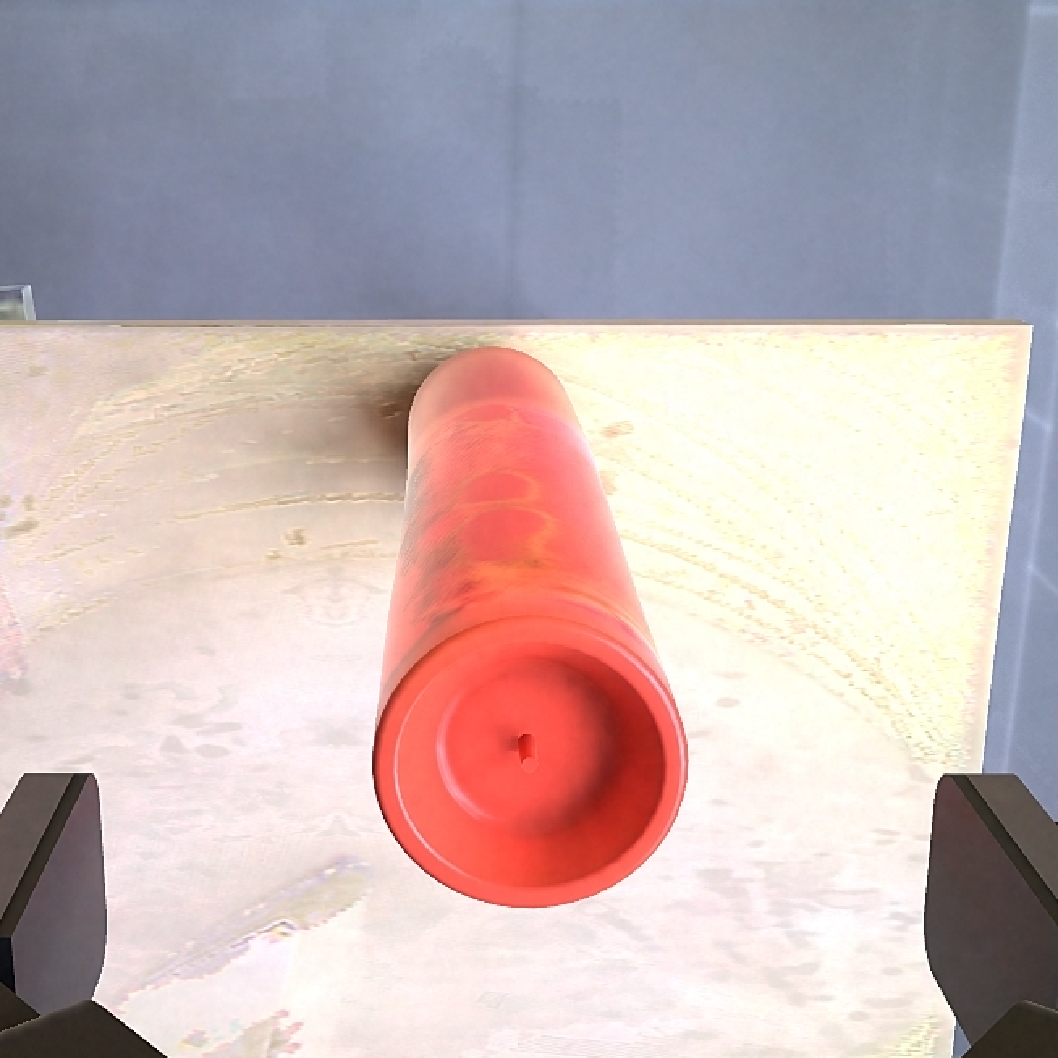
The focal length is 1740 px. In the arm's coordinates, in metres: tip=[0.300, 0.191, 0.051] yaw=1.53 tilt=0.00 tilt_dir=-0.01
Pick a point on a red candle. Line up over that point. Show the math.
Red candle: pixel (471, 714)
Where the gripper would land: (502, 722)
Gap right in the picture ≈ -0.004 m
Gap up in the picture ≈ 0.002 m
Picture right, in the arm's axes = (cos(yaw), sin(yaw)) = (cos(1.53), sin(1.53)) = (0.041, 0.999)
Picture up, in the arm's axes = (-sin(yaw), cos(yaw)) = (-0.999, 0.041)
Move = gap right × picture right + gap up × picture up = -0.004 × (0.041, 0.999) + 0.002 × (-0.999, 0.041) = (-0.002, -0.004) m
Target = tip + move = (0.300, 0.191) + (-0.002, -0.004) = (0.298, 0.187) m
Length of the move = √((-0.002)² + (-0.004)²) = 0.004 m
Lined up already (within 0.02 m)? 0.004 < 0.02, so yes
